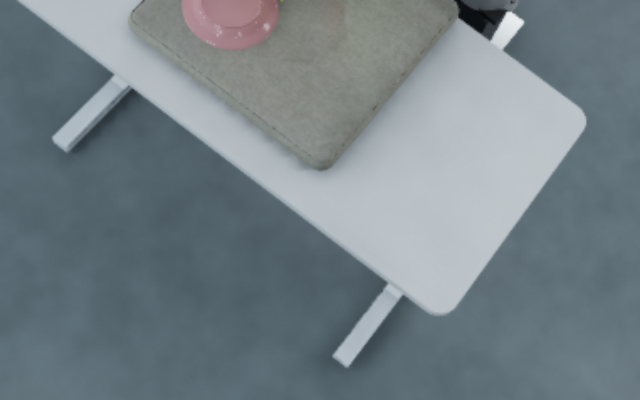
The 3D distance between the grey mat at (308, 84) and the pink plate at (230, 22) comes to 0.20 m.
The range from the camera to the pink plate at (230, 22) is 1.94 m.
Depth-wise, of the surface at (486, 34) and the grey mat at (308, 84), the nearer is the grey mat at (308, 84).
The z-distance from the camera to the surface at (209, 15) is 1.94 m.
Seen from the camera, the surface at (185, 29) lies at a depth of 1.94 m.
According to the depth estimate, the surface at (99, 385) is 2.42 m from the camera.
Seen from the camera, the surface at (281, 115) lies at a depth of 1.90 m.
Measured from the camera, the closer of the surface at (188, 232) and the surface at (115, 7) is the surface at (115, 7).
